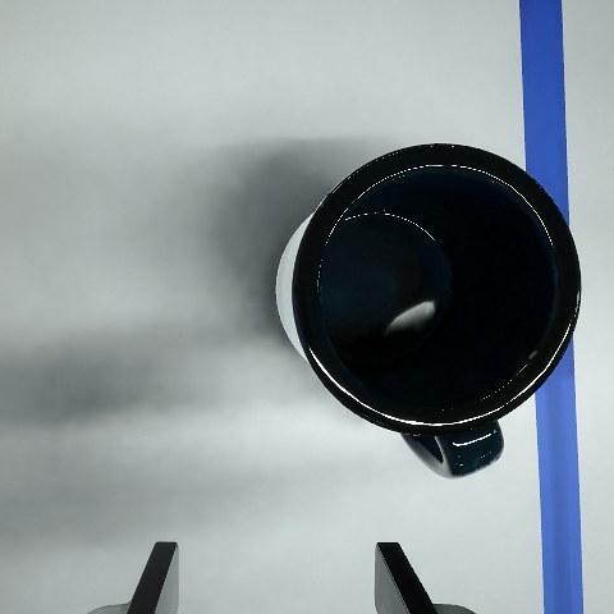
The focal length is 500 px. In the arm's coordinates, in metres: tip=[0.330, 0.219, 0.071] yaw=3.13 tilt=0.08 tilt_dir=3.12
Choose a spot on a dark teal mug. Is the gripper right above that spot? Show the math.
Dark teal mug: pixel (427, 324)
Spot straight below the gripper: (254, 450)
Gap right in the picture ≈ 0.088 m
Gap up in the picture ≈ 0.069 m
Picture right, in the arm's axes = (cos(yaw), sin(yaw)) = (cos(3.13), sin(3.13)) = (-1.000, 0.012)
Picture up, in the arm's axes = (-sin(yaw), cos(yaw)) = (-0.012, -1.000)
Move = gap right × picture right + gap up × picture up = 0.088 × (-1.000, 0.012) + 0.069 × (-0.012, -1.000) = (-0.089, -0.068) m
New position = tip + move = (0.330, 0.219) + (-0.089, -0.068) = (0.241, 0.151) m
Length of the move = √((-0.089)² + (-0.068)²) = 0.112 m
Lined up (within 0.02 m)? 0.112 ≥ 0.02, so no
